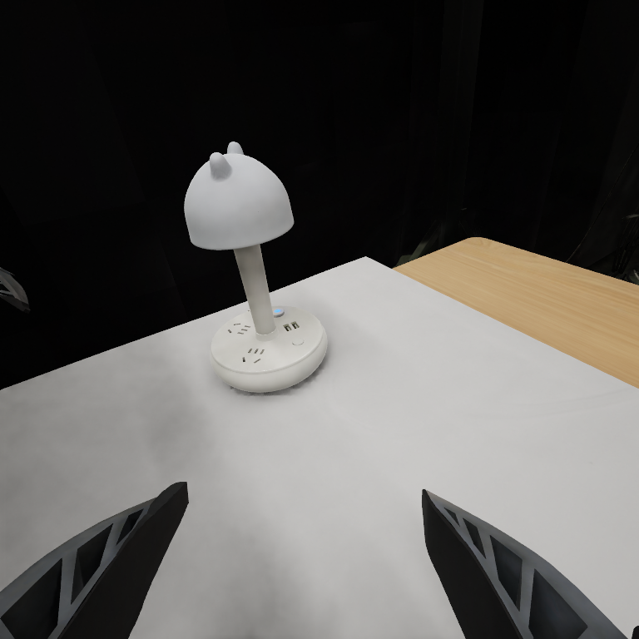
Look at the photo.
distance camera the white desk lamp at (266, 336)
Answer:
Estimated at 0.379 metres.
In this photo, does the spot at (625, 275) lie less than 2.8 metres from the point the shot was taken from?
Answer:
Yes
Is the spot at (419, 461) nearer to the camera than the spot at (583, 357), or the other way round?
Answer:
I'd say the spot at (419, 461).
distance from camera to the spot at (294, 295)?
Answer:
It's about 0.514 metres away.
